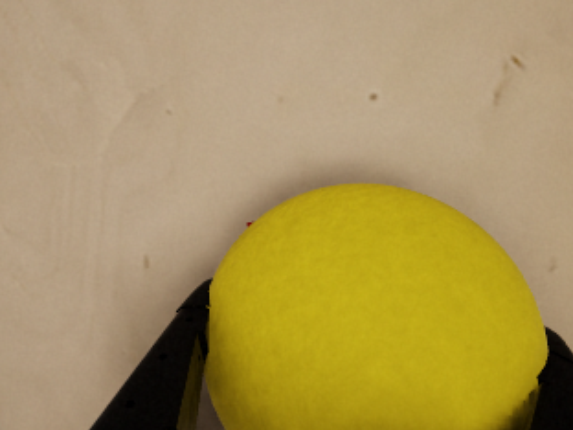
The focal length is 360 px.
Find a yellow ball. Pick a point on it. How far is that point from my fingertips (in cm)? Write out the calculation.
Where the fingertips would meet: pixel (276, 285), depth ≈ 9.7 cm
Yellow ball: pixel (458, 355), depth ≈ 6.3 cm
Forward = object depth − fingertip depth = 6.3 − 9.7 = -3.4 cm
Right of the fingertips ≈ 3.1 cm
Down from the fingertips ≈ 0.4 cm
Straight-line distance = √(forward² + right² + down²) = √((-3.4)² + 3.1² + 0.4²) = 4.6 cm
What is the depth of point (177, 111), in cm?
10.8
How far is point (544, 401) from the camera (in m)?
0.064
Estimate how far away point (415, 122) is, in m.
0.099
